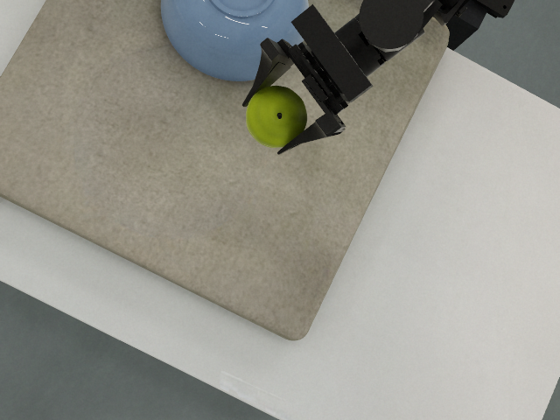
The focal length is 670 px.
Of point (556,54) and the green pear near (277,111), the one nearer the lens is the green pear near (277,111).
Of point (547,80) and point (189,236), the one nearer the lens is point (189,236).
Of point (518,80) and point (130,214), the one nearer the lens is point (130,214).
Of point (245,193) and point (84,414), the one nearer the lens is point (245,193).
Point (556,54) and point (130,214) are 1.47 m apart.
